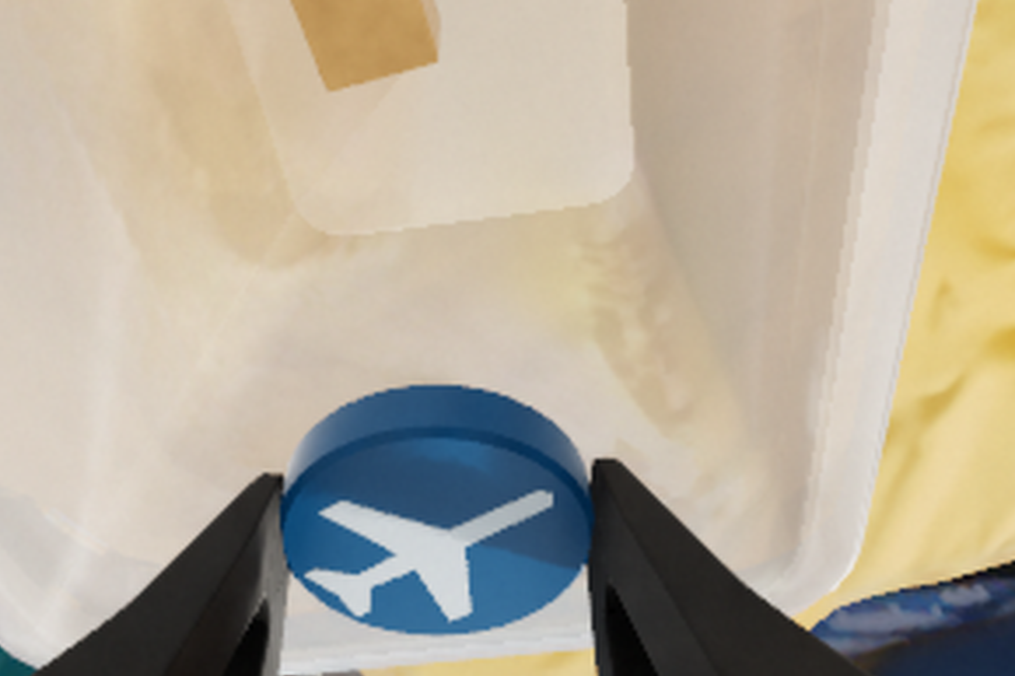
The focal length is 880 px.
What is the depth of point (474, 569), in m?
0.112
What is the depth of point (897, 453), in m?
0.359
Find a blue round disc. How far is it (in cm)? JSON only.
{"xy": [484, 481], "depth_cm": 10.2}
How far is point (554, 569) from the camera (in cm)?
11.2
